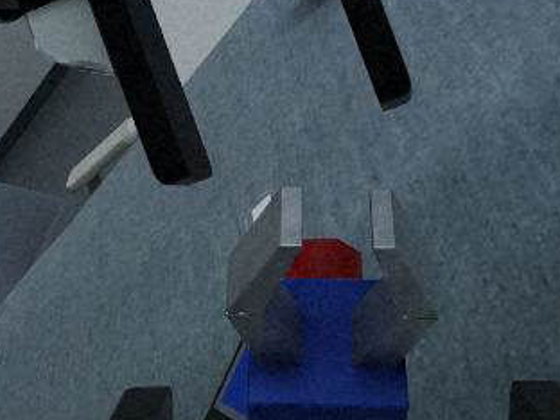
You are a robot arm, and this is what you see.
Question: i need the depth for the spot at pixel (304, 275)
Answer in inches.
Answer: 6.6 inches

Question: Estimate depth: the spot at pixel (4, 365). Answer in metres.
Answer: 0.809 metres

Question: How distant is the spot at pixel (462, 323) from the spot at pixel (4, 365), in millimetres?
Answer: 537 millimetres

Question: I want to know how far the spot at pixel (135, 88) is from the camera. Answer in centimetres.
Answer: 16.6 centimetres

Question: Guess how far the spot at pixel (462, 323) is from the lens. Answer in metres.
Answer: 0.376 metres

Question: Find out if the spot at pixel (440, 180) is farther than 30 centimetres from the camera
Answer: yes

